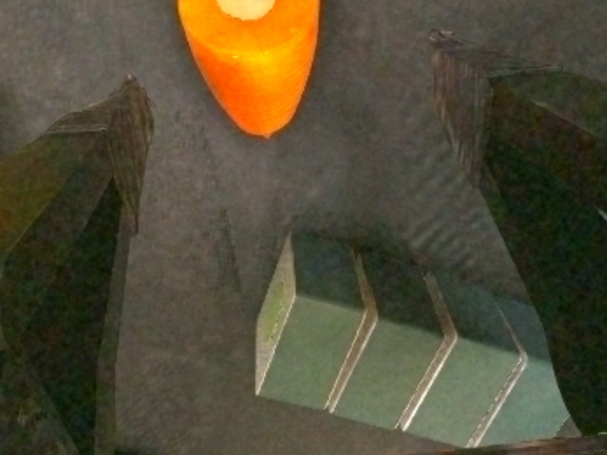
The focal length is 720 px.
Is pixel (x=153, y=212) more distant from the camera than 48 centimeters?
No
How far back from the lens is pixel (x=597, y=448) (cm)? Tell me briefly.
Somewhere near 7.2 centimeters.
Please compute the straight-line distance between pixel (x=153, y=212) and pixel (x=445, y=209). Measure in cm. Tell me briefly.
Best guess: 8.9 centimeters.
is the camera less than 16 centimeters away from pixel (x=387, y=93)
No
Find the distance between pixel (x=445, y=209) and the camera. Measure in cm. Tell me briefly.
Depth: 22.2 centimeters.
